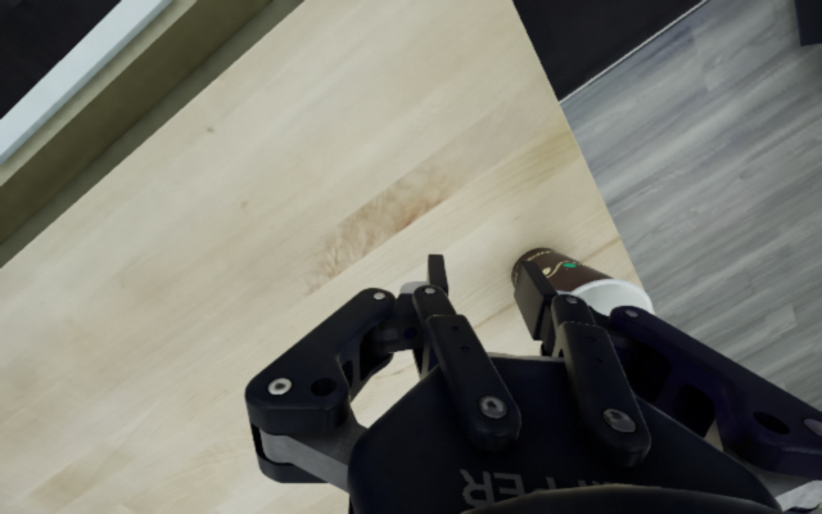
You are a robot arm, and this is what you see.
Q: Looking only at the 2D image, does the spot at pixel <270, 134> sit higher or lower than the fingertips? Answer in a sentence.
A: In the 2D image, the spot at pixel <270, 134> appears higher than the fingertips.
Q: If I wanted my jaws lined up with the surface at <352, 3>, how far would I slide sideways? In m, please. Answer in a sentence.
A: The lateral offset of the surface at <352, 3> from the gripper fingertips is 0.088 m to the left.
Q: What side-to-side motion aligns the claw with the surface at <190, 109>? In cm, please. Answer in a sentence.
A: Laterally, the surface at <190, 109> lies away from the gripper tips by 22.4 cm to the left.
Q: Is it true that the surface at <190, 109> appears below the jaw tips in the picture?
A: No.
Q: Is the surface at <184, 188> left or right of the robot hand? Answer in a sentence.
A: Compared with the jaws, the surface at <184, 188> is off to the left.
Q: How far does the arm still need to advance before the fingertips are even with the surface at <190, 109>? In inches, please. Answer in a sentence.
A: The axial distance from the jaws to the surface at <190, 109> is 5.4 in.
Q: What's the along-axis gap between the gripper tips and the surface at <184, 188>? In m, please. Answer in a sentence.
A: Along where the gripper points, the separation between its tips and the surface at <184, 188> is 0.134 m.
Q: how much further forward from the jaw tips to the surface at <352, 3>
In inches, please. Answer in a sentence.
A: The surface at <352, 3> lies ahead of the gripper tips, along the gripper axis, by 6.2 in.
